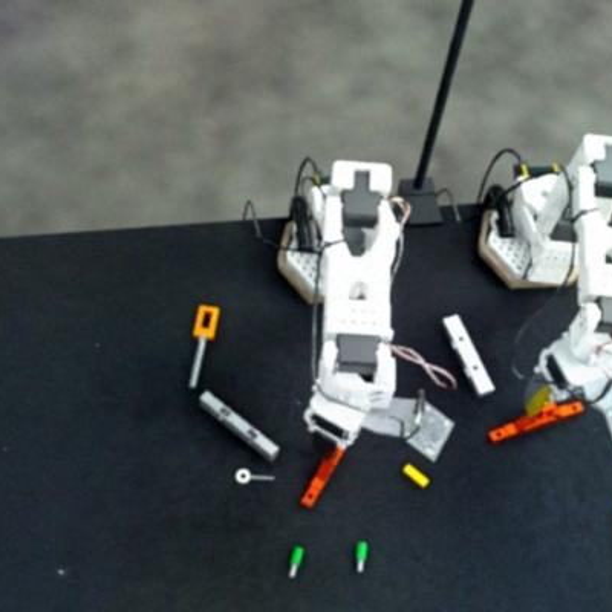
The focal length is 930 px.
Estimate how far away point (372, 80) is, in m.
2.228
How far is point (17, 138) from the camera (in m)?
2.025
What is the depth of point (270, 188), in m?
2.033
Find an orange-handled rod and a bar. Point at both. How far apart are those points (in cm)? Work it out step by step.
Orange-handled rod: pixel (207, 332), depth ≈ 99.2 cm
Bar: pixel (263, 444), depth ≈ 92.4 cm
Gap across the image ≈ 12.8 cm
Depth gap = 99.2 - 92.4 = 6.8 cm
Distance = √(gap across the image² + depth gap²) = √(12.8² + 6.8²) = 14.5 cm
